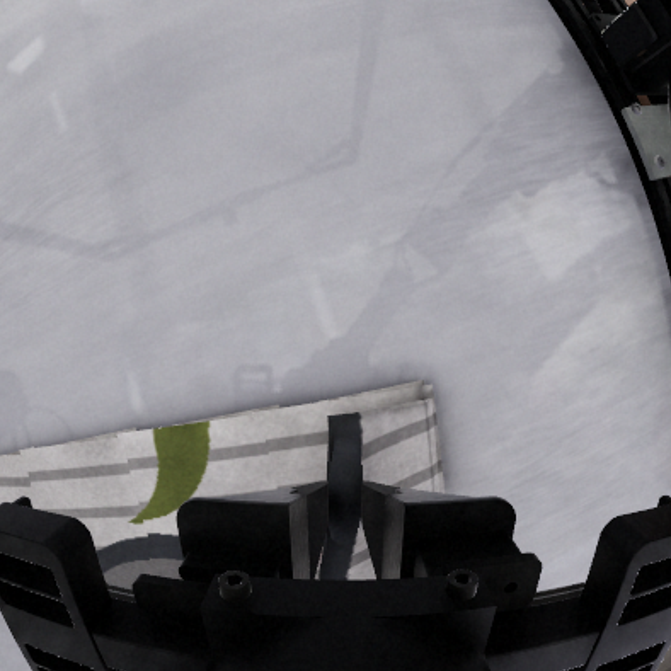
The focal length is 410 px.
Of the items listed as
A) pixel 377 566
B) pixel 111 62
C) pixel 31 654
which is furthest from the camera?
pixel 111 62

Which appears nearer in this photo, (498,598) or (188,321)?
(498,598)

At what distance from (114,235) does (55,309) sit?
6.0 cm

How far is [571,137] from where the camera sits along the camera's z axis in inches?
8.13

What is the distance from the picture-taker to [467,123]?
0.676ft

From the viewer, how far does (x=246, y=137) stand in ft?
0.675

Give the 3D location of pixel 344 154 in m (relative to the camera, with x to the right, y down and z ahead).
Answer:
(0.005, -0.098, 0.207)

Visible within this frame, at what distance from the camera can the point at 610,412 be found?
21.5 cm

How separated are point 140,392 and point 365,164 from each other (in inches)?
6.94

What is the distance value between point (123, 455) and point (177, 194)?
0.149 meters

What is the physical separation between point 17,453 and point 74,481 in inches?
2.17

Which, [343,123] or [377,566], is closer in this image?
[377,566]

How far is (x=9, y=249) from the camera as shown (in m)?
0.207

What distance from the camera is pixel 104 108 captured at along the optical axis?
0.203 metres

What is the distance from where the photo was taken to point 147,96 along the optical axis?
20.3 cm

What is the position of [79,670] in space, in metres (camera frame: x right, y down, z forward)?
(-0.068, 0.086, 0.066)

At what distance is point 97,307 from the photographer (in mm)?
210

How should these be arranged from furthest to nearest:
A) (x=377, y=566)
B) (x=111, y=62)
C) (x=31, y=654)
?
(x=111, y=62) → (x=377, y=566) → (x=31, y=654)

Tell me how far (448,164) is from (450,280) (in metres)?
0.065

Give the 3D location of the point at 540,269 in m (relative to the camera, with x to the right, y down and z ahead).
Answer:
(0.116, -0.038, 0.211)

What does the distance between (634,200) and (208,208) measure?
26.3 cm

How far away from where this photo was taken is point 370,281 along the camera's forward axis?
0.210 metres

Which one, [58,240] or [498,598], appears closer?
[498,598]
